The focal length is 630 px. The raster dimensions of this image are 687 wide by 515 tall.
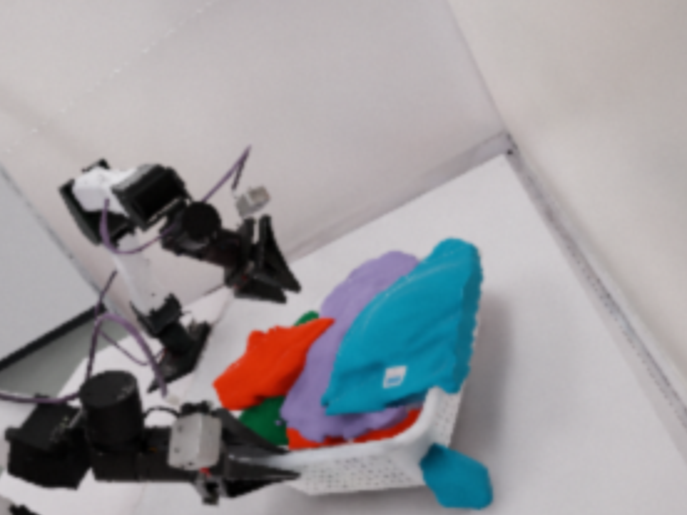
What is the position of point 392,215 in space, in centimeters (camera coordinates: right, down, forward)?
(9.9, -8.8, 139.1)

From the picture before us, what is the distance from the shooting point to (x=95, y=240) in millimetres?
1052

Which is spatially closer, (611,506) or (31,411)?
(611,506)

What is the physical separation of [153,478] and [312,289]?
2.290 feet

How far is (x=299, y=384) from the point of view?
0.73m

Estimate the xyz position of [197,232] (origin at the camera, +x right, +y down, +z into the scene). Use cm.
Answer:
(-19.4, -3.1, 81.1)

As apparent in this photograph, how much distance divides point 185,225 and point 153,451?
1.033 ft

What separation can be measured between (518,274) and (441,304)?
26.4cm

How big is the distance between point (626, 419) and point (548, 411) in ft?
0.25

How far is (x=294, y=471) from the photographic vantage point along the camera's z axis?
2.188 feet

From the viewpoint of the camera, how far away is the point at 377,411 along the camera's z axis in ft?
2.06

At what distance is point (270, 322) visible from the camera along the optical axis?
124.1cm

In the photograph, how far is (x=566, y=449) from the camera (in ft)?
1.96

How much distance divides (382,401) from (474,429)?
0.400 feet

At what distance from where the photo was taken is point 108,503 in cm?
94.6

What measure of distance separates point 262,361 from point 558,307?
37.0 centimetres

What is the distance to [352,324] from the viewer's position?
28.64 inches

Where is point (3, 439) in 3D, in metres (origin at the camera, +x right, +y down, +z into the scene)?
(-0.339, 0.181, 0.584)

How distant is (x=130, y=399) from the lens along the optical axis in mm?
571
